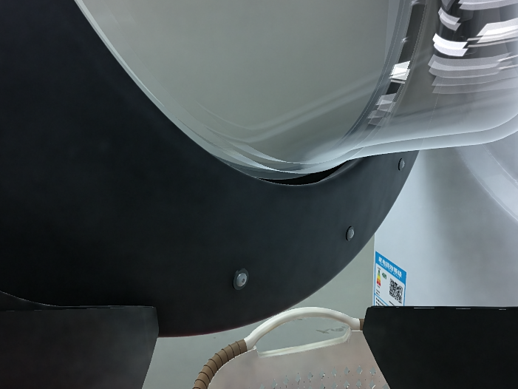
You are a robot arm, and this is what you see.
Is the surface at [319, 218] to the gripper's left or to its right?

right

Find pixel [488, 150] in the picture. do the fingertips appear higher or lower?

lower

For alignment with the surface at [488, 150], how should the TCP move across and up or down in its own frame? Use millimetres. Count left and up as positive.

-230, +4

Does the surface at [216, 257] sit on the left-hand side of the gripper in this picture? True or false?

true

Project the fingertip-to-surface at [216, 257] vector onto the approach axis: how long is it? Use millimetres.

26

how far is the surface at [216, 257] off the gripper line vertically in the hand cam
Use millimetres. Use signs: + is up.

+8

